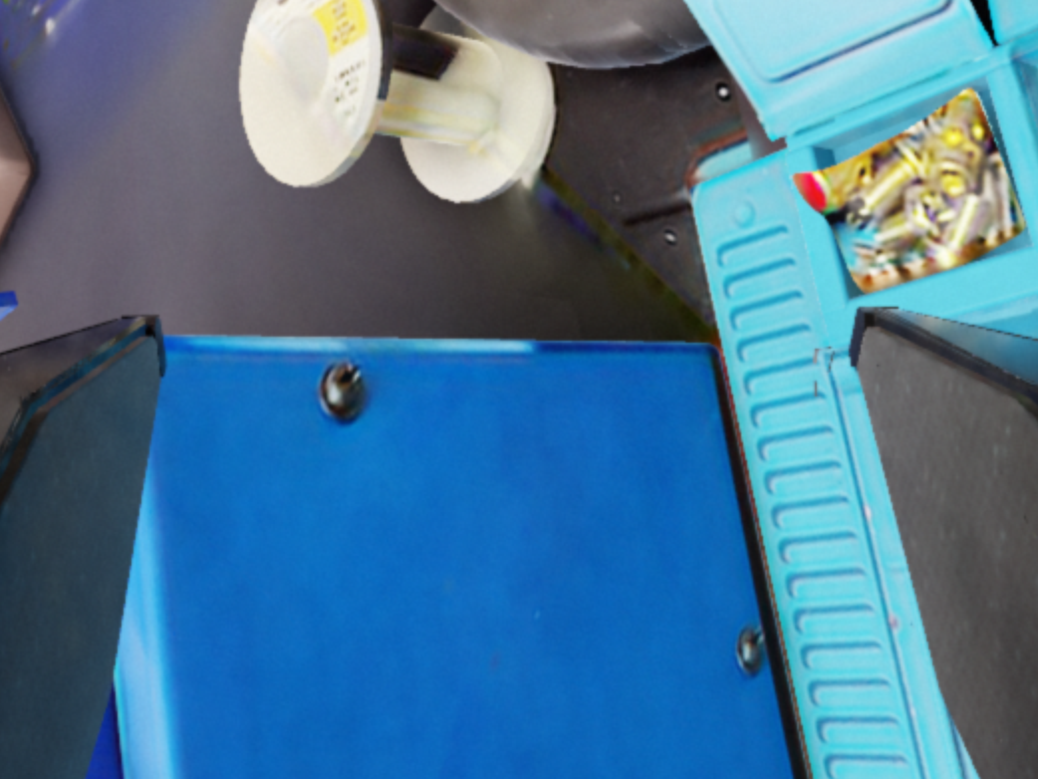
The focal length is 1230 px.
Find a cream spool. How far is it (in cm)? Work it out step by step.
Location: (319, 42)
Edge pixels: (249, 27), (518, 179)
Span in pixels = √((518 − 249)² + (179 − 27)²) = 309 px
Actual span ≈ 7.3 cm
Depth = focal length × actual span ÷ span in pixels = 1230 × 7.3 ÷ 309 = 29.1 cm
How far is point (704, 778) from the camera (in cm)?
21.0
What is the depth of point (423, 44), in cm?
28.2
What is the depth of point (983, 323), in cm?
20.8
